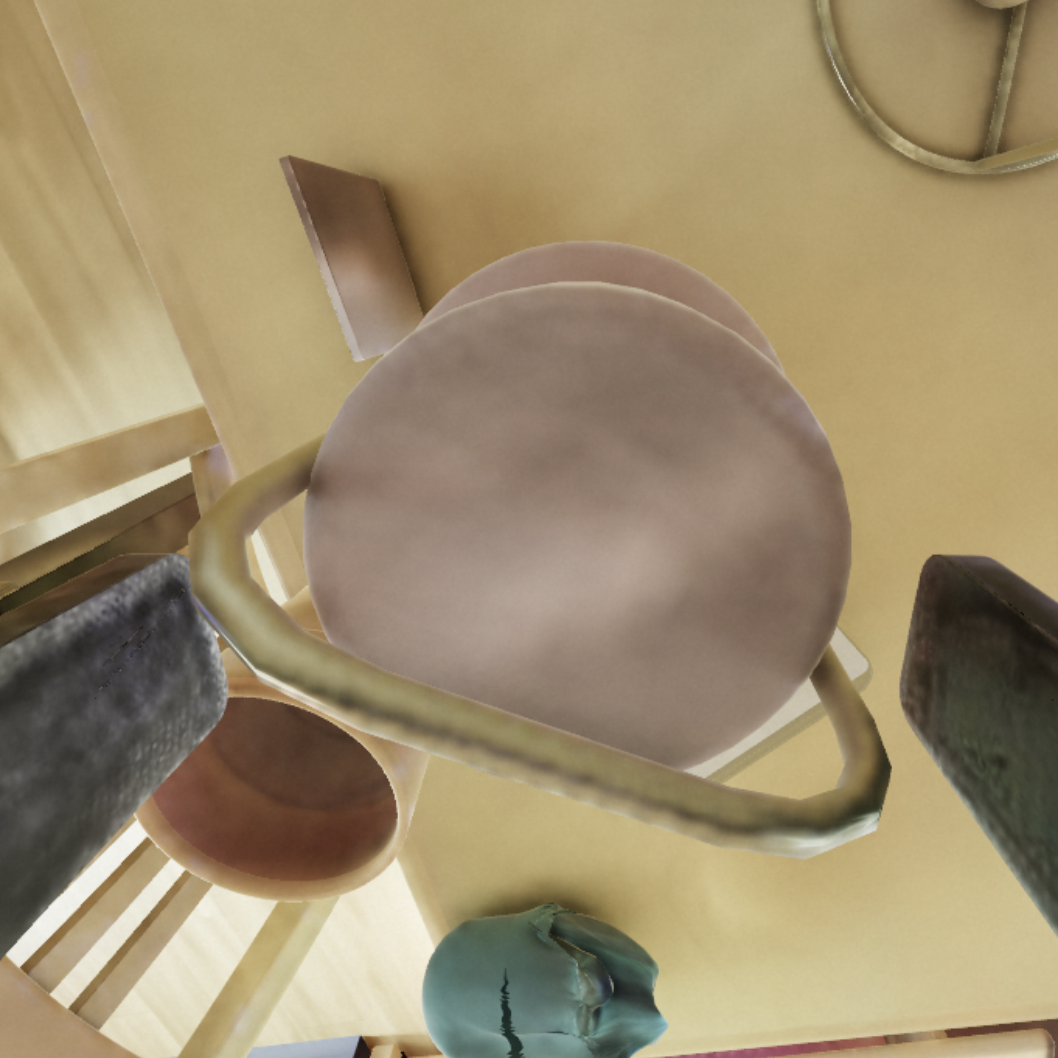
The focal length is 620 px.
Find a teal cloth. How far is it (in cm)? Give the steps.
Pixel: (591, 977)
Opposite edges: (422, 989), (654, 989)
Size in the image = 654 − 422 = 232 px
Real size ≈ 14.6 cm
Distance = focal length × real size ÷ size in the image = 620 × 14.6 ÷ 232 = 39.0 cm
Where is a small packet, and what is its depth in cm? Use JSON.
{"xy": [382, 291], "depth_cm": 25.5}
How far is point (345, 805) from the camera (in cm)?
28.8
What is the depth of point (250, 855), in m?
0.261
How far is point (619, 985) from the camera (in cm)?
37.5
